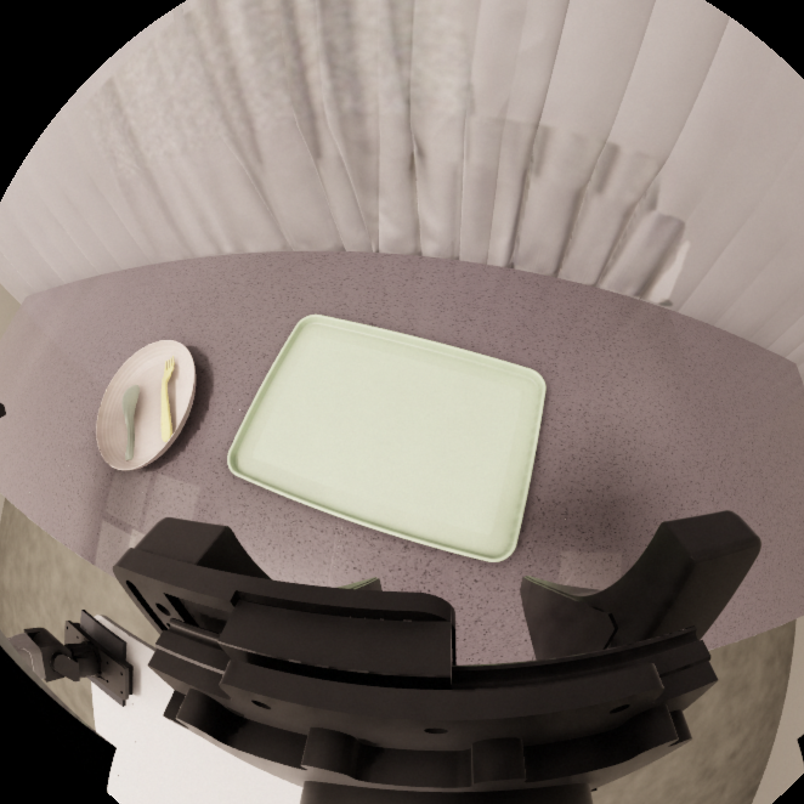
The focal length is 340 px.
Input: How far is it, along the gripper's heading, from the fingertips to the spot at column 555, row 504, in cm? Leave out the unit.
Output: 22.1
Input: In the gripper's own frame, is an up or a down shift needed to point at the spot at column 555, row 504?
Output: down
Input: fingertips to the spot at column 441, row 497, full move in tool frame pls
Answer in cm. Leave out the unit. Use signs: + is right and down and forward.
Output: [-1.0, 10.3, 21.7]
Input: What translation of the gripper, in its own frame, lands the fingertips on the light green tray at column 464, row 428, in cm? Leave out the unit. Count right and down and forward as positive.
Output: [1.8, 4.5, 28.3]
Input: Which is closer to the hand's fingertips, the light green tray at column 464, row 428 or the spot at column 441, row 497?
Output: spot at column 441, row 497
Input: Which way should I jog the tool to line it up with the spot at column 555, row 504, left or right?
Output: right
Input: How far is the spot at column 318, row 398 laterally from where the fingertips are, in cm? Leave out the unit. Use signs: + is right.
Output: -17.2
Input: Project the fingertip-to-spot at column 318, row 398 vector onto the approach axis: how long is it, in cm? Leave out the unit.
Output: 29.7
